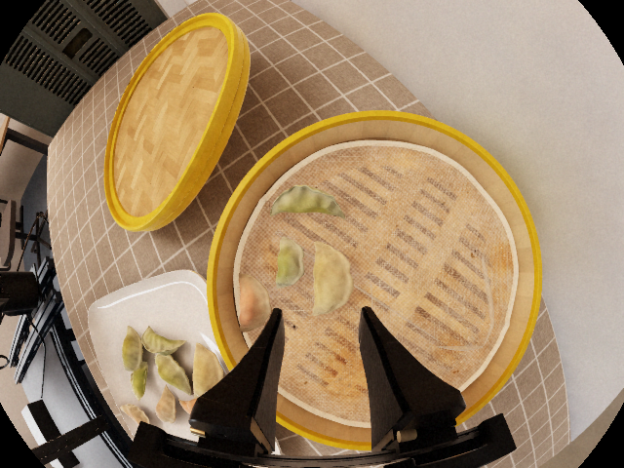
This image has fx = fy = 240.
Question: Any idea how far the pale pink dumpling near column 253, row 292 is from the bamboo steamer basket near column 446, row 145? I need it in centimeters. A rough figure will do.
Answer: Approx. 20 cm

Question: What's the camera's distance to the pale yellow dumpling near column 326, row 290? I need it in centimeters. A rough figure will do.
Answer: Approx. 17 cm

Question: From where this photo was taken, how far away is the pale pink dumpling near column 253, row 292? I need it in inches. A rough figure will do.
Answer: Approx. 7 in

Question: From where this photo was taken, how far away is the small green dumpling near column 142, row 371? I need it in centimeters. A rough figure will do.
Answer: Approx. 21 cm

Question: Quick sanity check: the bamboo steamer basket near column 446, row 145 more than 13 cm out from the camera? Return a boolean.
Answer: True

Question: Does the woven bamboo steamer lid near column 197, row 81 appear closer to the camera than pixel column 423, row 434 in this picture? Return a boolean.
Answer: False

